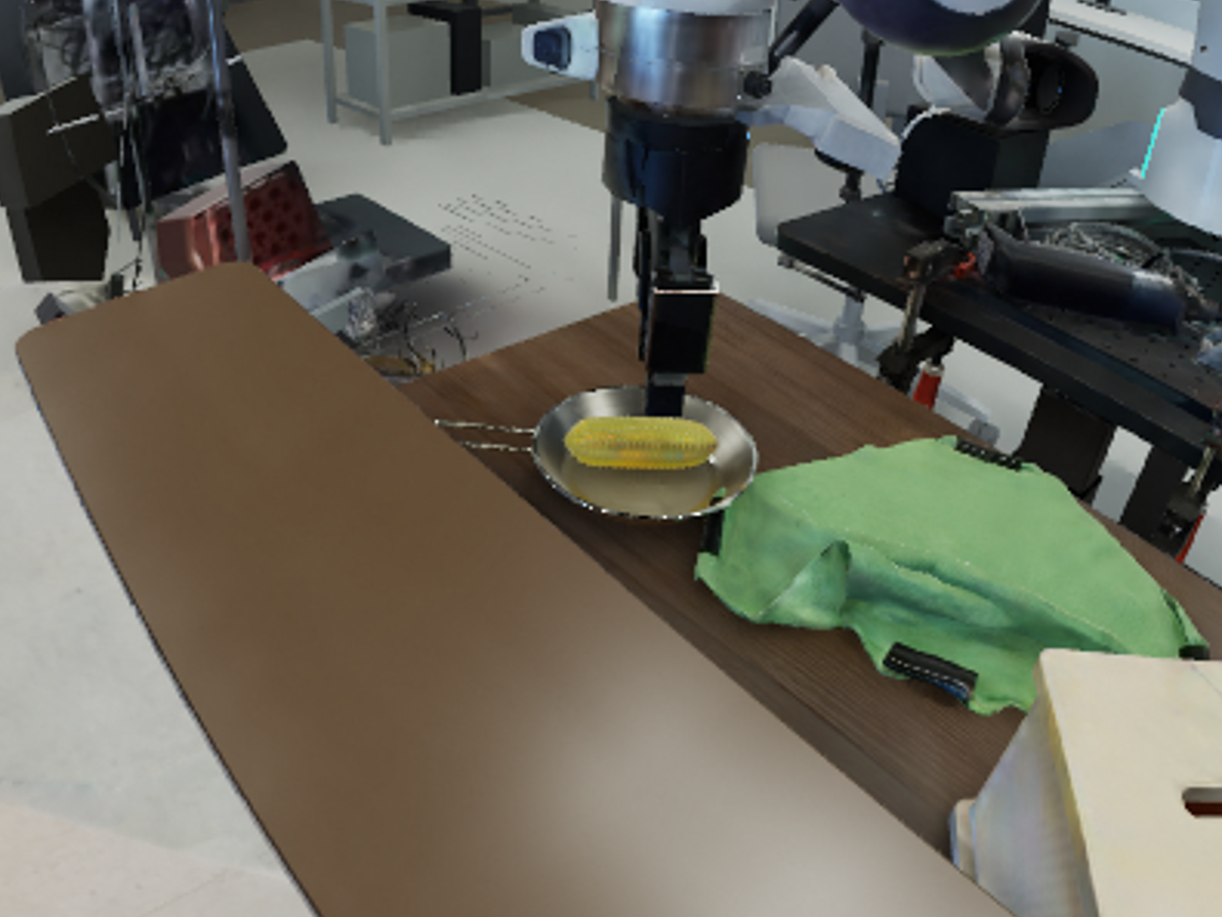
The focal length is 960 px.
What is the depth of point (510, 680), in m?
0.30
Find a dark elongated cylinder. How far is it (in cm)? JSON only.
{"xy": [1059, 267], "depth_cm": 66.9}
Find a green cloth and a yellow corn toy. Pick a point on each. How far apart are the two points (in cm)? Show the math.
Green cloth: pixel (942, 575), depth: about 48.1 cm
Yellow corn toy: pixel (621, 439), depth: about 57.8 cm
Difference across the image: about 18.1 cm
Depth difference = 57.8 - 48.1 = 9.7 cm
Straight-line distance = sqrt(difference across the image^2 + depth difference^2) = sqrt(18.1^2 + 9.7^2) = 20.5 cm
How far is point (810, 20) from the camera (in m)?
0.82
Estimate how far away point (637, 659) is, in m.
0.31
